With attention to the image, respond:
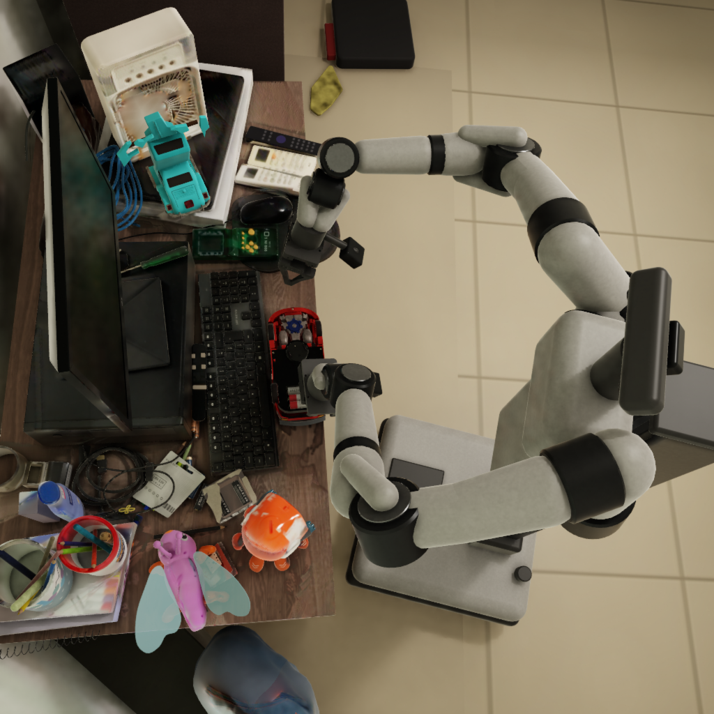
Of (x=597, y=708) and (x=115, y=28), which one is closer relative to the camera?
(x=115, y=28)

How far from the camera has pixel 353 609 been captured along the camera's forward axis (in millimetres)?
1899

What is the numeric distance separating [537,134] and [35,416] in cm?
213.1

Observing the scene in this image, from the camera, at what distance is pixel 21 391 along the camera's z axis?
1.297 m

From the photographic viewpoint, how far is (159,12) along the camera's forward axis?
1.246m

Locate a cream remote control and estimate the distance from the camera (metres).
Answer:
(300,161), 1.530 metres

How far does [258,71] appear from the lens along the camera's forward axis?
1693 millimetres

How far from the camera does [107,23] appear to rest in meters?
1.527

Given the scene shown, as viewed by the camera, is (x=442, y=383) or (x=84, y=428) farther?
(x=442, y=383)

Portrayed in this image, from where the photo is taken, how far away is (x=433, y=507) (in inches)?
29.34

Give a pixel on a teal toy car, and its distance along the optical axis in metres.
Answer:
[178, 200], 1.357 metres

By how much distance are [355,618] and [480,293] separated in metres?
1.129

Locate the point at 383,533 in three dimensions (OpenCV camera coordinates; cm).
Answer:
(2.9, 19.3, 73.6)

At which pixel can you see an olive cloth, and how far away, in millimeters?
[328, 91], 2571 millimeters

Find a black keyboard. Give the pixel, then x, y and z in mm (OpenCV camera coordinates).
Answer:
(233, 401), at (-240, 86, 1304)

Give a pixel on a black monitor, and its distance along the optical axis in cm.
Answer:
(88, 356), 91.7 cm

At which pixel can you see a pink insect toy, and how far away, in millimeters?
(166, 582), 1115 millimeters

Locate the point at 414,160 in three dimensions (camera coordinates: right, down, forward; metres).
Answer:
(0.093, -0.318, 1.086)

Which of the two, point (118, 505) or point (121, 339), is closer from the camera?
point (121, 339)

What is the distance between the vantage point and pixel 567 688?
6.147ft

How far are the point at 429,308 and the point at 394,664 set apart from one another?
1.105 meters

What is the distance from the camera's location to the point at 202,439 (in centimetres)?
129.4

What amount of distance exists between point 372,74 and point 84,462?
1996mm
